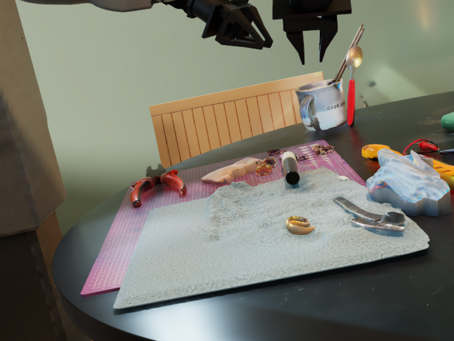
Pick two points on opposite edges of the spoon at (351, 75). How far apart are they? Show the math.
Actual size ~ 11.1 cm
Edges: (347, 110), (356, 45)
Size in pixels = sqrt((356 - 347)**2 + (110 - 45)**2) = 66 px
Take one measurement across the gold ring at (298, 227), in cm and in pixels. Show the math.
Actual size ~ 2.3 cm
Edges: (289, 227), (314, 227)
Size in pixels = 314 - 289 = 25 px
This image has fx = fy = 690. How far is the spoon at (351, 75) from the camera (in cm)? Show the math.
Distance from the camera = focal length * actual size / size in pixels = 690 * 11.1 / 66 = 116.0 cm
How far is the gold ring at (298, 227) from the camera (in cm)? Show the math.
Distance from the camera = focal length * actual size / size in pixels = 690 * 2.3 / 25 = 63.5 cm
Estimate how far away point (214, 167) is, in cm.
102.9
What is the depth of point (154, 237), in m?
0.734
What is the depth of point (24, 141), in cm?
92.7
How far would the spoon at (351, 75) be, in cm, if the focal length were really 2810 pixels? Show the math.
Distance from the camera = focal length * actual size / size in pixels = 2810 * 11.1 / 66 = 472.6 cm
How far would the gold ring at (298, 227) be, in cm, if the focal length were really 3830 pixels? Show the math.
Distance from the camera = focal length * actual size / size in pixels = 3830 * 2.3 / 25 = 352.4 cm
